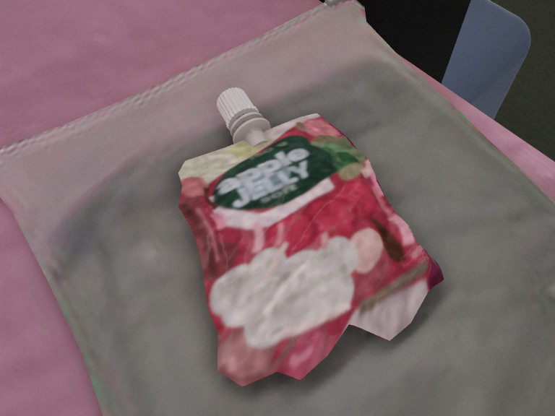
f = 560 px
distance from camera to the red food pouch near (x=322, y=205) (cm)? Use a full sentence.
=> The picture puts the red food pouch near (x=322, y=205) at a depth of 23.4 cm.
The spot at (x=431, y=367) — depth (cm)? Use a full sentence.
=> Seen from the camera, the spot at (x=431, y=367) lies at a depth of 22.5 cm.
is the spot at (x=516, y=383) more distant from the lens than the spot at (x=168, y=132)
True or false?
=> false
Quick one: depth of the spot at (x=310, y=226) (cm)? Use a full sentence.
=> The camera sees the spot at (x=310, y=226) at a depth of 22.9 cm.
